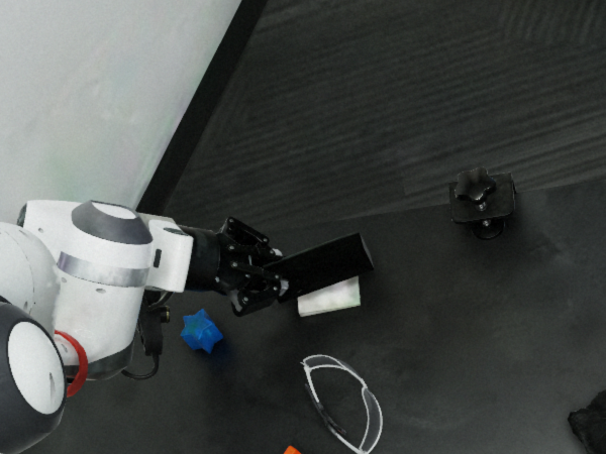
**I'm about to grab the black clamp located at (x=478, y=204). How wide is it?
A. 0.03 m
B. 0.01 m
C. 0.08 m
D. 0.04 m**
C.

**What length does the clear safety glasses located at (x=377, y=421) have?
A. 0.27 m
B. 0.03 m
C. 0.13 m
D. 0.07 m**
C.

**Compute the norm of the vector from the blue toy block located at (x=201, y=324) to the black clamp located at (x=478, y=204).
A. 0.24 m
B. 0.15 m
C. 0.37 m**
C.

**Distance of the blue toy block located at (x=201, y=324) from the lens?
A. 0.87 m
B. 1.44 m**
B.

